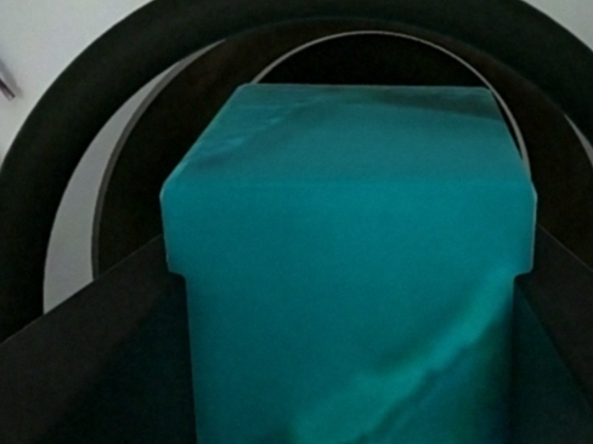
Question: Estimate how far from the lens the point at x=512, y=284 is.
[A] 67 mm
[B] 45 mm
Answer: A

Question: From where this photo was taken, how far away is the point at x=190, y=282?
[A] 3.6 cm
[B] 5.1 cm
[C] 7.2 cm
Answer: C

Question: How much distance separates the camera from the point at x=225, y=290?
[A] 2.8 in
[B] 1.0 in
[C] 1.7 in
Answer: A

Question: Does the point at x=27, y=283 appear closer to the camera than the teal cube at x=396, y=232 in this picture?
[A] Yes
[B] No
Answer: B

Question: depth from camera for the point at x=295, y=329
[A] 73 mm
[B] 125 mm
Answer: A

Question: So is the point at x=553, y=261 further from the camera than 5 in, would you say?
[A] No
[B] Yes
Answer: A

